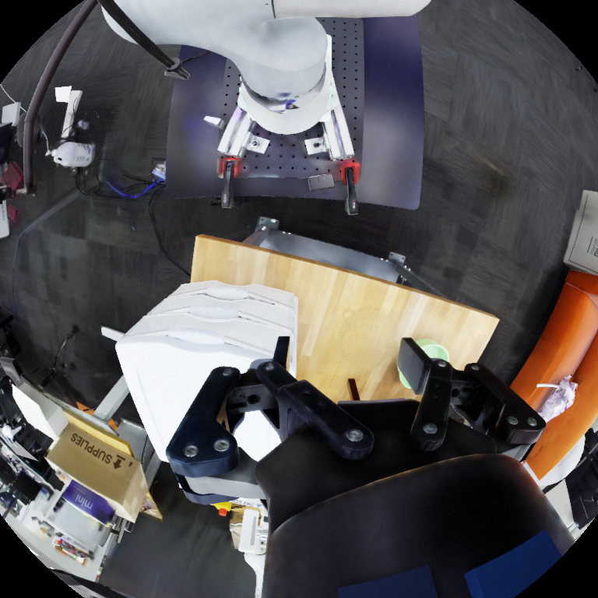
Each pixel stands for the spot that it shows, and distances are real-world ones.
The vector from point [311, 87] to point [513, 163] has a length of 1646 mm.
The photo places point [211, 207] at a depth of 1188 mm.
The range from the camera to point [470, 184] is 1110 mm.
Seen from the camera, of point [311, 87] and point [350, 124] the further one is point [350, 124].
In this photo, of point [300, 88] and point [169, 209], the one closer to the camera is point [300, 88].
